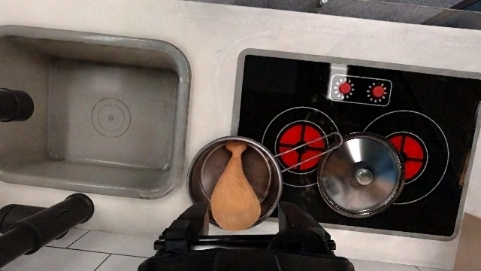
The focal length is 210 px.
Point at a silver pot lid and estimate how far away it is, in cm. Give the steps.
Pixel: (367, 170)
Edge pixels: (329, 205), (394, 145)
Apparent span = √((394 - 329)² + (205 - 145)²) = 88 px
Actual span ≈ 9.9 cm
Distance from the camera = focal length · actual span / apparent span = 210 · 9.9 / 88 = 23.6 cm
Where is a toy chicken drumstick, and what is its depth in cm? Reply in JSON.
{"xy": [240, 205], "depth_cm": 19.8}
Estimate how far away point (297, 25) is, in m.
0.237
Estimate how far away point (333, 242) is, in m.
0.116
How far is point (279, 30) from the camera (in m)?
0.238
